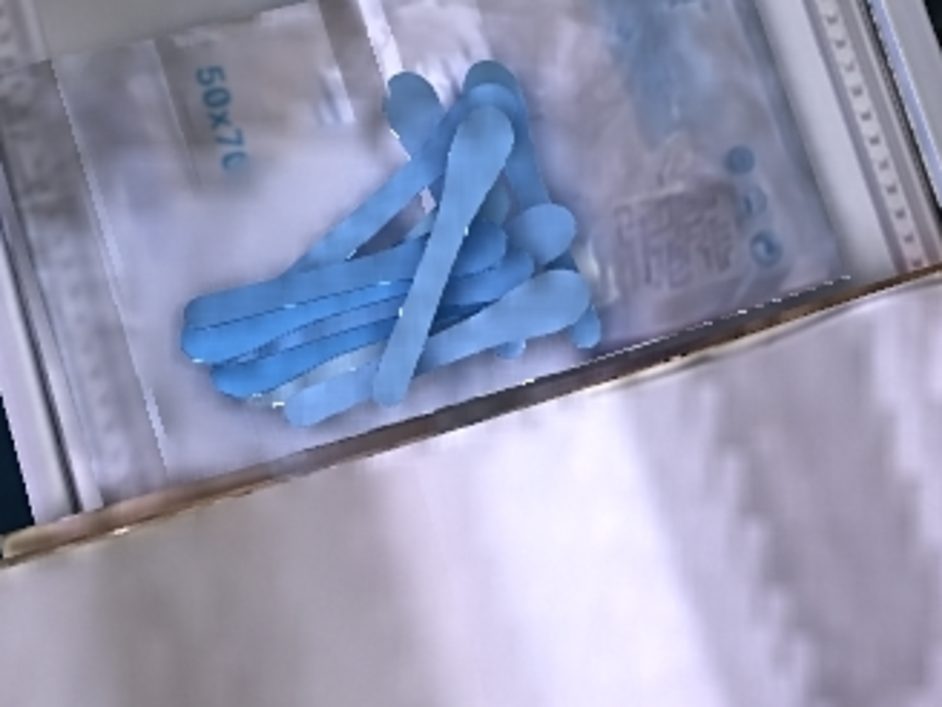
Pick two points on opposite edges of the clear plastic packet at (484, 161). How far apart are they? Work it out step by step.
Actual size: about 28.7 cm
Opposite edges: (40, 295), (777, 74)
Apparent size = sqrt((777 - 40)^2 + (295 - 74)^2) = 769 px
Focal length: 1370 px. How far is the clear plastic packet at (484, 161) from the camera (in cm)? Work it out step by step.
Depth = focal length * actual size / apparent size = 1370 * 28.7 / 769 = 51.1 cm
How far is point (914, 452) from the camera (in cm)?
49.3
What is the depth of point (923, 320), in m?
0.49
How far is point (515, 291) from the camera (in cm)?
51.4
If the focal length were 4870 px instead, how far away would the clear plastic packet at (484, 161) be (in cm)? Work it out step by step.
Depth = focal length * actual size / apparent size = 4870 * 28.7 / 769 = 181.8 cm
